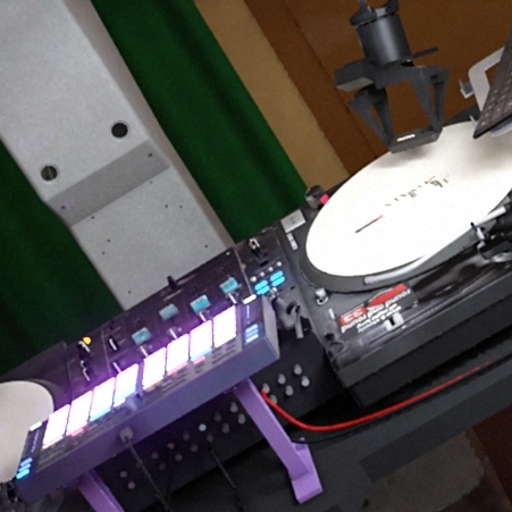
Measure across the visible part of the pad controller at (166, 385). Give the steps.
Real size ≈ 33.8 cm
Edges: (17, 473), (275, 321)
Size in pixels = √((275 − 17)² + (473 − 321)²) = 299 px
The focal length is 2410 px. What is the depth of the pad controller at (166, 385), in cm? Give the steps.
Depth = focal length × real size / size in pixels = 2410 × 33.8 / 299 = 272.4 cm
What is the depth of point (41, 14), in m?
3.380
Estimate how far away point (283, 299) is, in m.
2.947
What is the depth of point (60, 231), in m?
4.984
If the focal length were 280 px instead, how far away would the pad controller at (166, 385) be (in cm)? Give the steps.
Depth = focal length × real size / size in pixels = 280 × 33.8 / 299 = 31.7 cm
